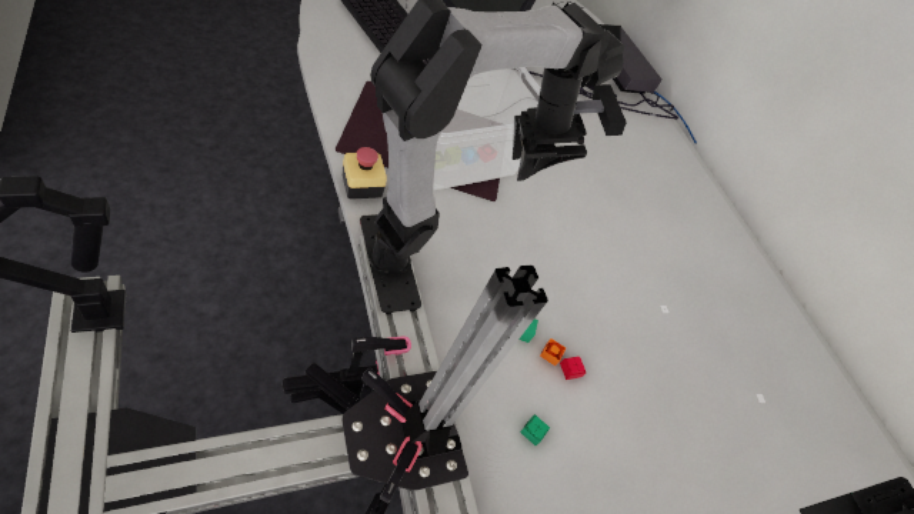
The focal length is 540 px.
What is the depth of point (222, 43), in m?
2.313
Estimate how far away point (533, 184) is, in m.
1.191
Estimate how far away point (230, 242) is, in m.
1.763
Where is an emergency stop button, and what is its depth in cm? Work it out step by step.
Location: (357, 167)
Edges: (364, 147), (364, 198)
Size in pixels = 198 − 147 = 51 px
Actual size ≈ 9.8 cm
Depth = focal length × actual size ÷ size in pixels = 540 × 9.8 ÷ 51 = 103.8 cm
